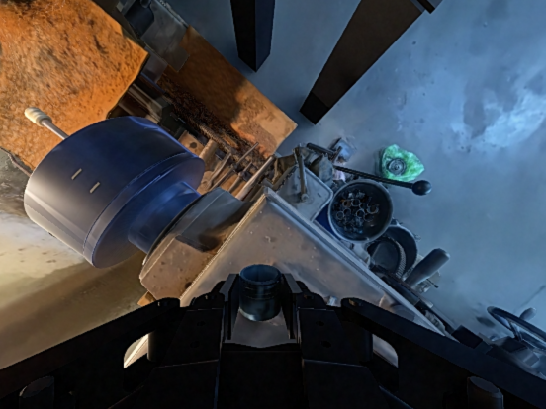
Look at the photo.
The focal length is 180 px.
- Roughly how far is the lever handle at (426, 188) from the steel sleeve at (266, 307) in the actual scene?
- 591mm
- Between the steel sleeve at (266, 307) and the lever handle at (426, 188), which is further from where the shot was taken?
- The lever handle
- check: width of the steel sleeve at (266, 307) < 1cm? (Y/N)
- N
